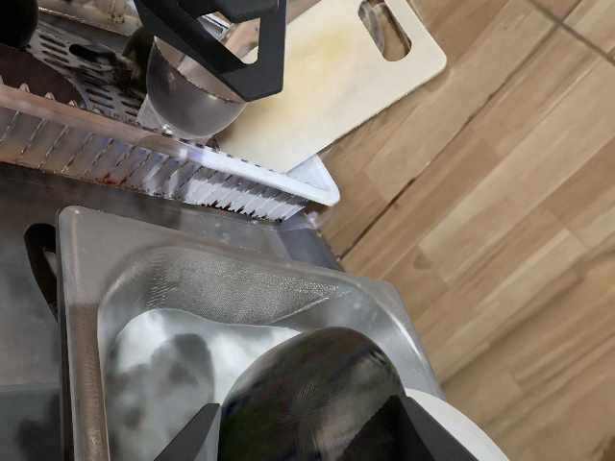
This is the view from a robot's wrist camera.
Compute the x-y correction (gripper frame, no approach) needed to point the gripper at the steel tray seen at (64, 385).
0.095 m left; 0.062 m down

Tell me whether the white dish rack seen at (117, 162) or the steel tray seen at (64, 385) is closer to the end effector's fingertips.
The steel tray

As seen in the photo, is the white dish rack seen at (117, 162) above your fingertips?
Yes

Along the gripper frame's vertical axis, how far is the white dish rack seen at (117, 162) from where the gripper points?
0.054 m down

